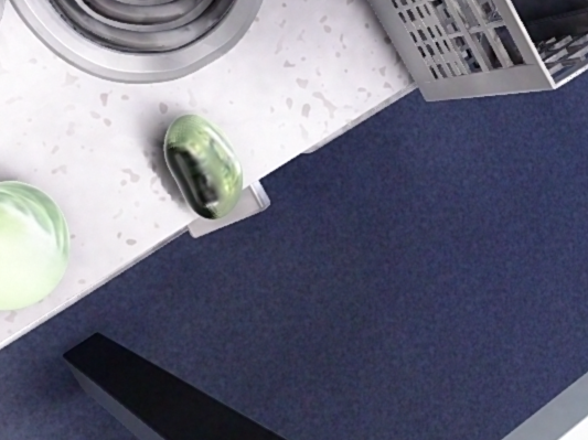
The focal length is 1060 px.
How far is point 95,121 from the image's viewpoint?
1.498ft

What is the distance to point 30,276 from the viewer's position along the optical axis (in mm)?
399

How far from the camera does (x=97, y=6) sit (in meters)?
0.443

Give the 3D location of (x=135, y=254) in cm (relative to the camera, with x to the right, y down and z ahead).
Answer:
(-6.9, 1.5, 46.4)

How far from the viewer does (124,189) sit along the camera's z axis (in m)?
0.462

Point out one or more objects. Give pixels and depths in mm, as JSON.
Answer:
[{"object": "green toy cabbage", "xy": [12, 250], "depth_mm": 390}, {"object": "green toy vegetable", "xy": [191, 139], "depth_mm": 431}]

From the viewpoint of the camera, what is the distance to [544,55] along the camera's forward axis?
470mm

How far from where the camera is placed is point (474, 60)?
0.520 metres

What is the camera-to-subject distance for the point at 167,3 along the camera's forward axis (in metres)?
0.453

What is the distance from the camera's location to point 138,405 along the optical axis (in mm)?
735

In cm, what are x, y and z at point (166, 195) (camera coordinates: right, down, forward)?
(-5.7, -1.1, 46.9)
